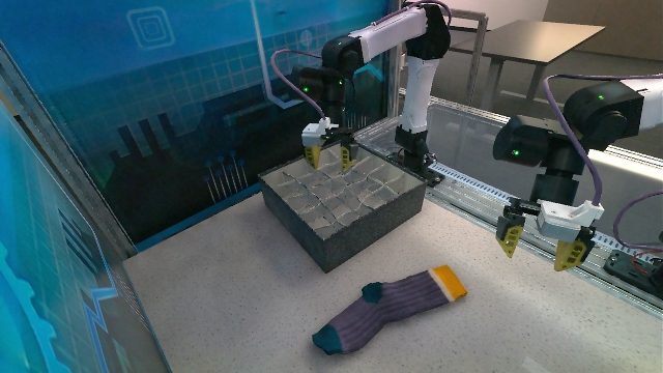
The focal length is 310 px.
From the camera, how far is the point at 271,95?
913 mm

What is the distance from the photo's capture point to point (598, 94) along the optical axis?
1.415 ft

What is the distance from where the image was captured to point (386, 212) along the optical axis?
0.739 metres

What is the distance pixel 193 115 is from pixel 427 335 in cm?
72.0

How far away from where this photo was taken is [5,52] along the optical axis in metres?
0.532

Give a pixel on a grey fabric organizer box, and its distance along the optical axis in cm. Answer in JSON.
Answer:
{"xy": [330, 249], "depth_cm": 67.0}

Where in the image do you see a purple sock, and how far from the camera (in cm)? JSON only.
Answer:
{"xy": [348, 330], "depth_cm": 57.6}

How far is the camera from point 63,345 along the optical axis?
9.41 inches

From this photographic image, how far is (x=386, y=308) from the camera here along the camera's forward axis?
610 millimetres

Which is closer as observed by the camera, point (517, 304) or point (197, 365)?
point (197, 365)

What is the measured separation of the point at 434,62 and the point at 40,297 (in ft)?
2.684

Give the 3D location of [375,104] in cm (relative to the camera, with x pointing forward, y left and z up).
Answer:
(124.2, -17.4, 32.5)

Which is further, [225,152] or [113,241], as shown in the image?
[225,152]

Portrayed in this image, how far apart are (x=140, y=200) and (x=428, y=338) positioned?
729 mm

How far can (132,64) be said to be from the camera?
25.88 inches

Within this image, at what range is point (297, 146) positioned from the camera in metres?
1.062

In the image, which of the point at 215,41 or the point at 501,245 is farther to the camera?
the point at 215,41

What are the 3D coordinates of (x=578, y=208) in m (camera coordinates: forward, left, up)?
(0.421, -0.331, -0.030)

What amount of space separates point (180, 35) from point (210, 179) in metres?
0.372
